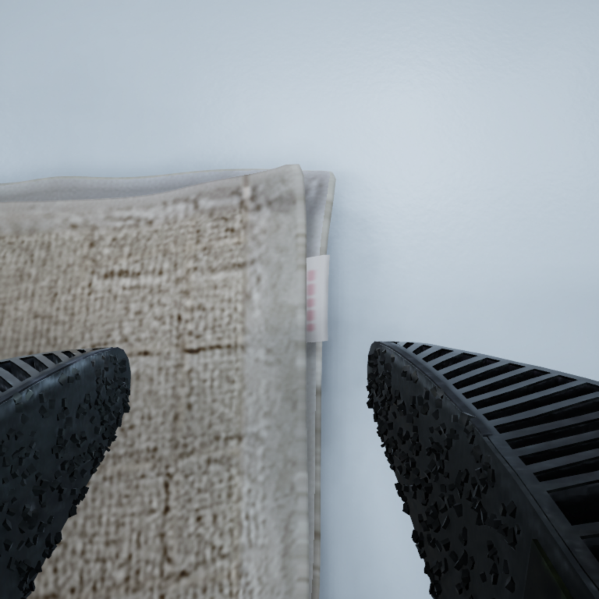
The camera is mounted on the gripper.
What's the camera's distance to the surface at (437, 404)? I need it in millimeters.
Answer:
Estimated at 74 millimeters.
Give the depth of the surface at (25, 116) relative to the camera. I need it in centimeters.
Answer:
The surface at (25, 116) sits about 21.7 centimeters away.
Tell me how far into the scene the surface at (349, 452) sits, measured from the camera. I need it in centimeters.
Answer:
The depth is 17.1 centimeters.
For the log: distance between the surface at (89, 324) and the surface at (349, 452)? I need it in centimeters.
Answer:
I'd say 8.1 centimeters.
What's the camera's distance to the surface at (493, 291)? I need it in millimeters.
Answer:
Depth: 191 millimeters.
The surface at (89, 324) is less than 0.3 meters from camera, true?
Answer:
Yes.
